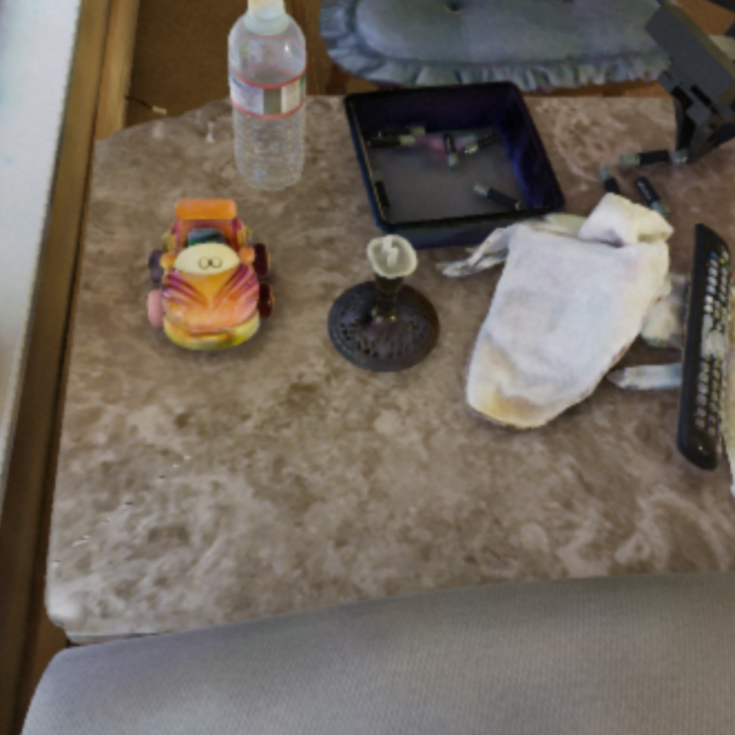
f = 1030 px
What's the camera's distance to the surface at x=18, y=519? (in m) Number only.
1.126
Estimate the distance that separates the dark candlestick located at x=370, y=322 and the surface at x=18, y=519. (in m) Number only.
0.503
need distance the white cloth located at x=532, y=344 to the clear plastic bottle located at x=282, y=107
(in m) Number only.
0.286
Distance of the white cloth located at x=532, y=344 from the lens? (in m) Number only.
0.823
What distance separates the dark candlestick located at x=370, y=322 from the camera? (in m) Number only.
0.843
what depth is the surface at x=680, y=523 at
(in m) Number only.
0.775
Would you say the surface at x=368, y=468 lies more than 1.1 m from where the camera is?
No
How far apart are the surface at x=680, y=523 and the black box located at x=430, y=209 in real space, point to point? (in m) Number only.
0.352
